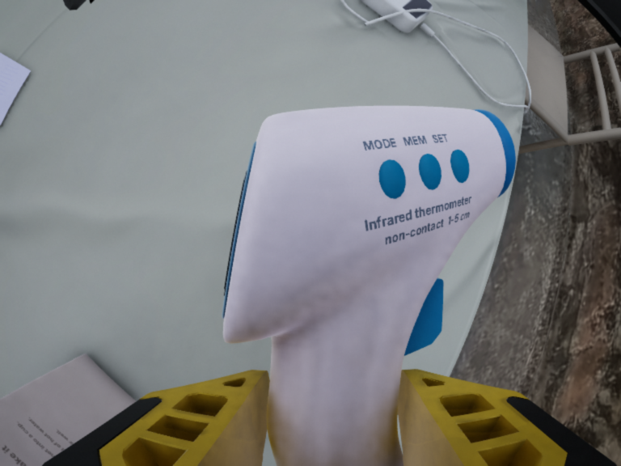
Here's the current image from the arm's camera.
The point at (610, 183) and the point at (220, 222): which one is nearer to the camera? point at (220, 222)
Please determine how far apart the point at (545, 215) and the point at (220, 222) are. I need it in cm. 119.2
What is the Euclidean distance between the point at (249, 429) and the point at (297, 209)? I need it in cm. 5.8
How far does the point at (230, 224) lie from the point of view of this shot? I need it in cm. 22.8
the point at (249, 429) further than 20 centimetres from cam No.
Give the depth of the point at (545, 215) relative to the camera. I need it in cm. 93.5
